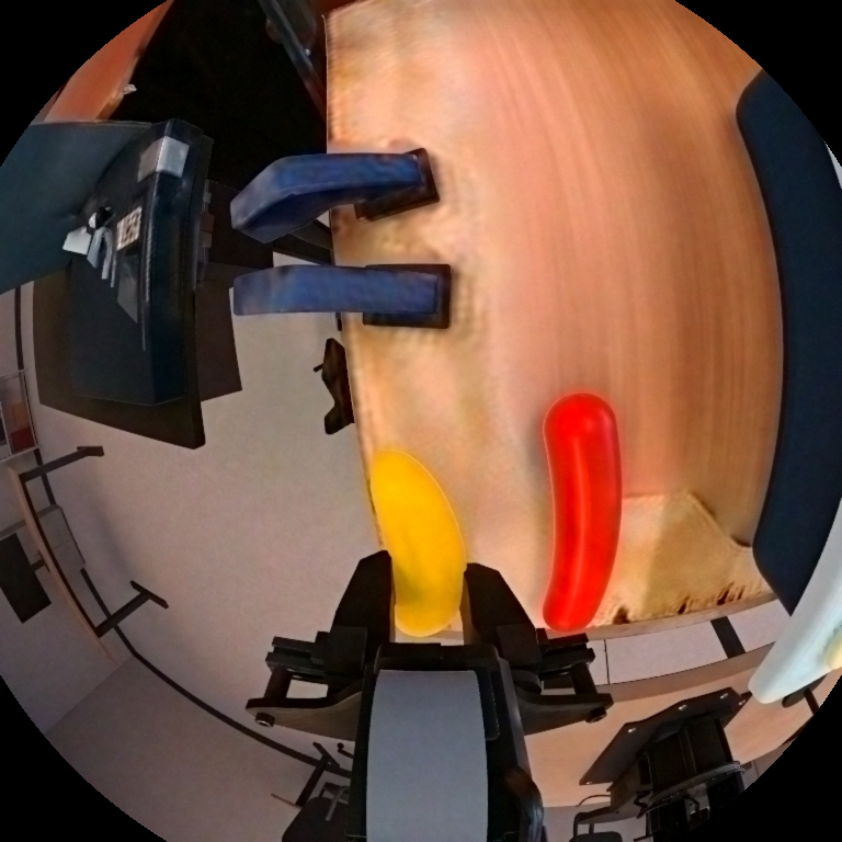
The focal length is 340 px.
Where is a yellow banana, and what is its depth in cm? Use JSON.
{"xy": [416, 512], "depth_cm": 10.8}
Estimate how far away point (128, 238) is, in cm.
22.4
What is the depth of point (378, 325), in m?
0.125
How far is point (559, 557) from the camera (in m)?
0.117
